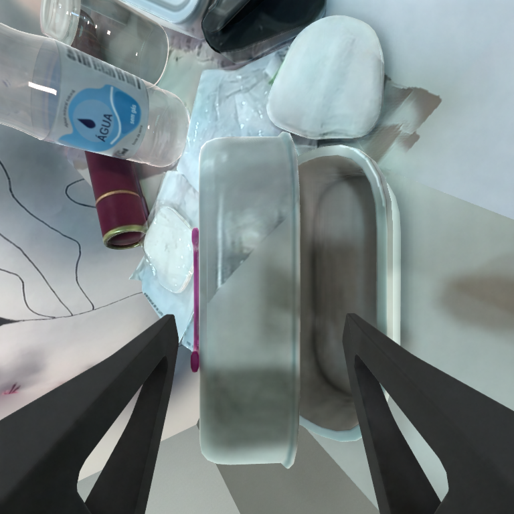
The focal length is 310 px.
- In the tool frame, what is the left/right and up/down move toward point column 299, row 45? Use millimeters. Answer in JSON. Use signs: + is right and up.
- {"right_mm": 23, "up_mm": 95}
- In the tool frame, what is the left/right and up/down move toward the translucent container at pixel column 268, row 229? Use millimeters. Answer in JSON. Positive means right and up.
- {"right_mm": 3, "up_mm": 33}
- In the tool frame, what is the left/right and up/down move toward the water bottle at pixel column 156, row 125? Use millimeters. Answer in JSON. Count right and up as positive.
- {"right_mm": -85, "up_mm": 44}
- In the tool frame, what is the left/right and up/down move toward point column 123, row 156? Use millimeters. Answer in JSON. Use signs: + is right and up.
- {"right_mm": -116, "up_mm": 20}
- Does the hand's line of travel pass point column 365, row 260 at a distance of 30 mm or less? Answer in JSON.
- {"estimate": false}
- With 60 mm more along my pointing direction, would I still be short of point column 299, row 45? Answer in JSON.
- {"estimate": true}
